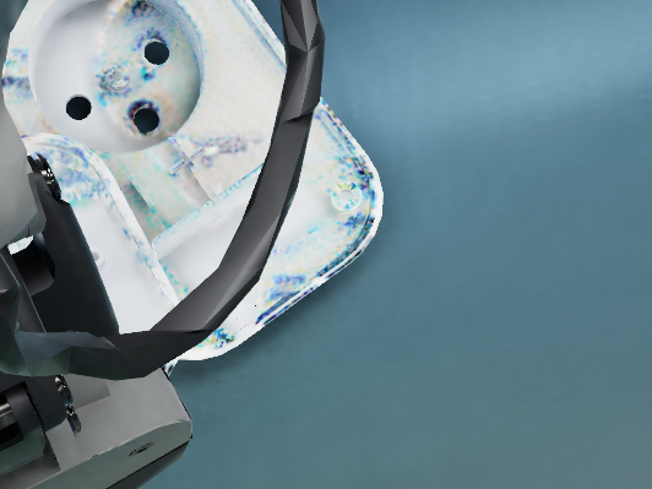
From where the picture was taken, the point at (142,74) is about 723 mm away.
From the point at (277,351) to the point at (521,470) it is 52 mm.
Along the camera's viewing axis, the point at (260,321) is 700 mm out.
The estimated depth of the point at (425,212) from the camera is 721 mm.
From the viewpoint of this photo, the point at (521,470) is 703 mm away.
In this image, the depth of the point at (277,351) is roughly 712 mm.
